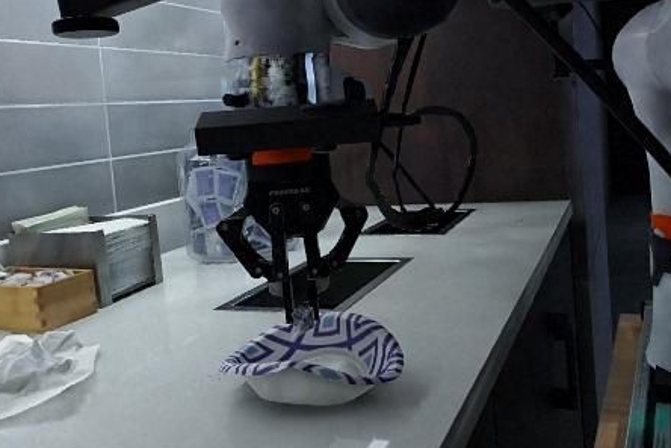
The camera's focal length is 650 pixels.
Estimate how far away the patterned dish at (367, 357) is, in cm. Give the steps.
True size ≈ 13.8 cm
Edges: (243, 378), (398, 343)
Apparent size = sqrt((398 - 243)^2 + (378 - 343)^2) = 159 px
Depth = focal length * true size / apparent size = 650 * 13.8 / 159 = 56.4 cm
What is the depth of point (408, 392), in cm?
55.8
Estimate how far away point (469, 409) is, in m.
0.54
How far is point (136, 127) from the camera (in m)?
1.27
